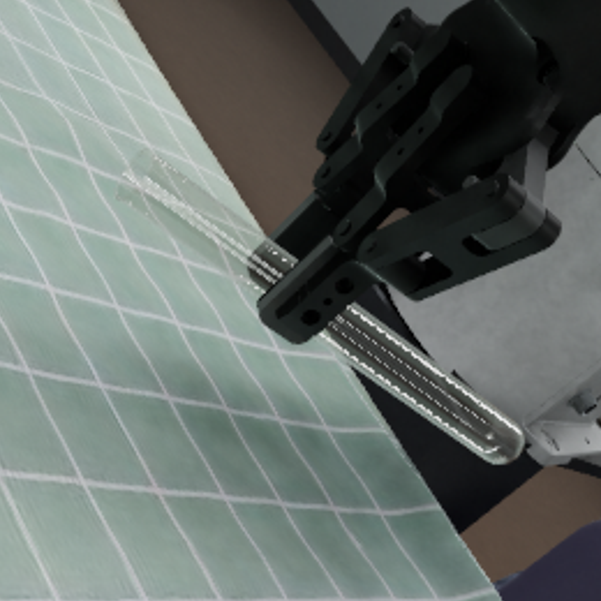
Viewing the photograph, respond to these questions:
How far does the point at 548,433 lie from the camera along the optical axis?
32.84 inches

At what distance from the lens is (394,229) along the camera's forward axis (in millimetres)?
409

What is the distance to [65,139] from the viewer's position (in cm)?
60.8

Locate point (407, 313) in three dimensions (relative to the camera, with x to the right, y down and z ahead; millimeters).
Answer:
(65, 8, 808)

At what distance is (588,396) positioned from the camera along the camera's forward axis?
2.717 ft

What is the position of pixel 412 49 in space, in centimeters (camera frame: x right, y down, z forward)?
(3.9, -8.8, 47.5)

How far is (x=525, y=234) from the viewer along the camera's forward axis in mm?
387

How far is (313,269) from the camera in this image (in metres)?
0.439

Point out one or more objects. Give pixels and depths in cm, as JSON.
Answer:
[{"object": "long clear cylinder", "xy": [428, 377], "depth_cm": 48.7}]

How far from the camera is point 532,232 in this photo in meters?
0.386

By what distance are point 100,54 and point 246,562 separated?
374 mm

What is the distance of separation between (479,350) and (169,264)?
0.834 ft

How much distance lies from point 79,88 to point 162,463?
27.2 centimetres

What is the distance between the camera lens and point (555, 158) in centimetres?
40.0

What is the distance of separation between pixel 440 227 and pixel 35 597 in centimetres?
15.7
